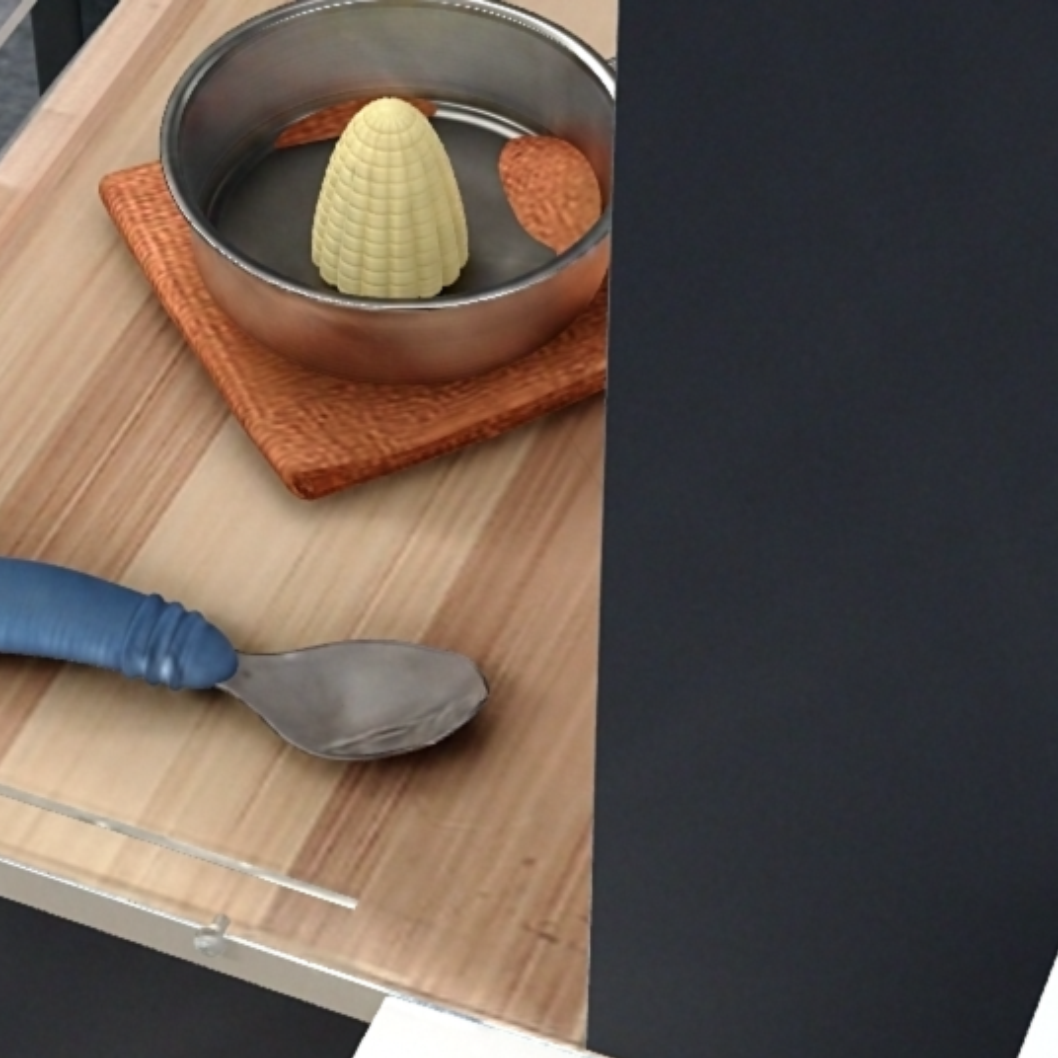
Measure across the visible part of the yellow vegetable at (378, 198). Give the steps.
True size ≈ 2.8 cm
Opposite edges: (319, 198), (459, 198)
Size in pixels = 459 − 319 = 140 px
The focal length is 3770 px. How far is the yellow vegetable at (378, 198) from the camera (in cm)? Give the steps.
Depth = focal length × true size ÷ size in pixels = 3770 × 2.8 ÷ 140 = 75.4 cm
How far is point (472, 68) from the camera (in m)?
0.789
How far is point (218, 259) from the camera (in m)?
0.738
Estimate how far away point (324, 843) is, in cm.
67.9
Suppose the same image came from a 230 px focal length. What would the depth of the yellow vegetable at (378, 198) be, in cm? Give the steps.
Depth = focal length × true size ÷ size in pixels = 230 × 2.8 ÷ 140 = 4.6 cm
